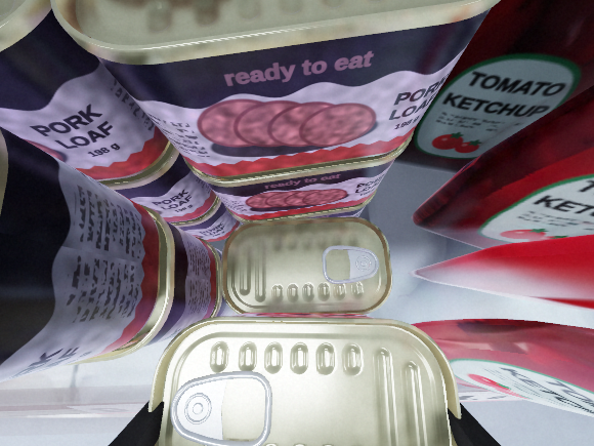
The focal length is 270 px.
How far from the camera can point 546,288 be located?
0.305ft

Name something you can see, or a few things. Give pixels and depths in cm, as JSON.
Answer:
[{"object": "thin ketchup pouch", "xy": [537, 271], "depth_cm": 8.1}]

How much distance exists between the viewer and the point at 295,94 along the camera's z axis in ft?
0.219

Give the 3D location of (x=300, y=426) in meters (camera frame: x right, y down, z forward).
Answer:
(0.001, 0.065, 0.086)

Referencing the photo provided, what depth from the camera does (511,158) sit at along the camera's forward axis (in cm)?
11.2

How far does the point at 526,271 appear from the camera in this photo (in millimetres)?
85

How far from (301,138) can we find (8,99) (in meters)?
0.073

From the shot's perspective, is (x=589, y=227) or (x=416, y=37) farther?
(x=589, y=227)

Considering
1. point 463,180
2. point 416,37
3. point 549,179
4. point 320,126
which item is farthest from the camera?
point 463,180

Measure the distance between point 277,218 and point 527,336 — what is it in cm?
12.3

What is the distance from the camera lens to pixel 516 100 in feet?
0.419

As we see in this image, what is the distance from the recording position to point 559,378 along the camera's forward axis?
8.3cm

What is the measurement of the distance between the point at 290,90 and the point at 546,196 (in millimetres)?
117

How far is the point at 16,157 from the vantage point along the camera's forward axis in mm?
51

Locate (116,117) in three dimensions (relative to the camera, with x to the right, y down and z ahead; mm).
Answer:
(-55, -32, 82)

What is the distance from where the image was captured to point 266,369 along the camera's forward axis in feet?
0.299

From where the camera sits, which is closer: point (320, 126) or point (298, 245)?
point (320, 126)

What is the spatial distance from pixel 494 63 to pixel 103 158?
158mm
